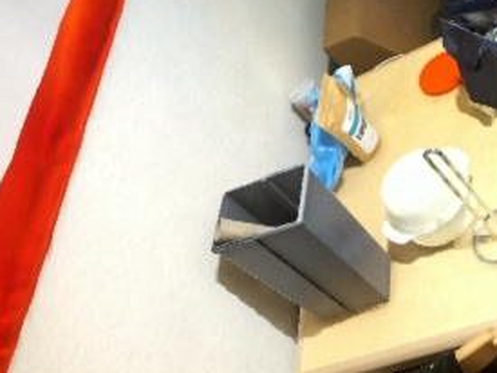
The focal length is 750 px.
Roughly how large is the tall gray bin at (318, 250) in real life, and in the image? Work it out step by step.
Actual size ≈ 36.9 cm
Edges: (242, 185), (349, 309)
Apparent size = sqrt((349 - 242)^2 + (309 - 185)^2) = 164 px
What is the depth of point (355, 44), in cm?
219.5
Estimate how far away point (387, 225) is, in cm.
164.2
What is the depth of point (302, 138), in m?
2.11
